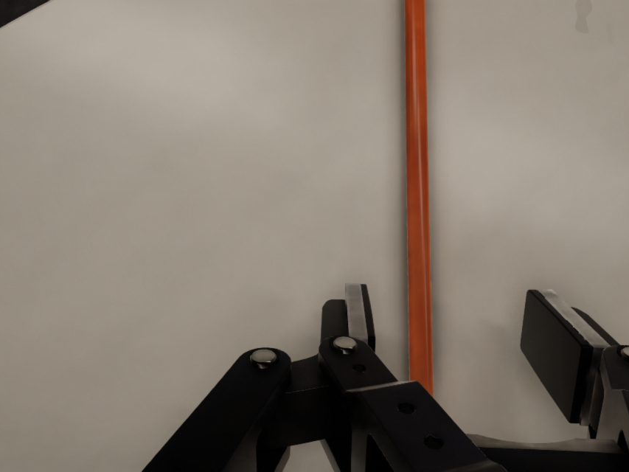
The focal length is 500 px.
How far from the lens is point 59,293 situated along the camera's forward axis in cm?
18.2

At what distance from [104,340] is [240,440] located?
0.111 metres

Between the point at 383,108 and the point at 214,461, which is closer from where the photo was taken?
the point at 214,461

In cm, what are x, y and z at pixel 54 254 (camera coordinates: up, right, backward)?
(-0.7, -9.7, -18.5)

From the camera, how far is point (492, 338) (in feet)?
0.581

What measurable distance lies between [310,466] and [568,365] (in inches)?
3.54

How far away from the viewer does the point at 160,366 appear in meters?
0.177

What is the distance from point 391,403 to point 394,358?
0.297ft

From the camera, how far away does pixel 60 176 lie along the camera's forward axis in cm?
19.0

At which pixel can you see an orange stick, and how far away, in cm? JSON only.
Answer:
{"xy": [414, 223], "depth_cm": 17.7}

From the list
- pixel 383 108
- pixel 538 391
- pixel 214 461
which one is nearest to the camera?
pixel 214 461

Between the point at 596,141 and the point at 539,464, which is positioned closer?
the point at 539,464

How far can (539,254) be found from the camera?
182mm

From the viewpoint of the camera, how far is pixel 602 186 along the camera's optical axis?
0.187 metres

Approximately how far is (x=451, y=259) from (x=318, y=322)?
5.3 cm

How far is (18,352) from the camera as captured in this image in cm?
17.8

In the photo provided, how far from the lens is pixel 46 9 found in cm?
20.4

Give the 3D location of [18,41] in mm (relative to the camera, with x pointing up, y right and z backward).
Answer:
(79, -120, -201)
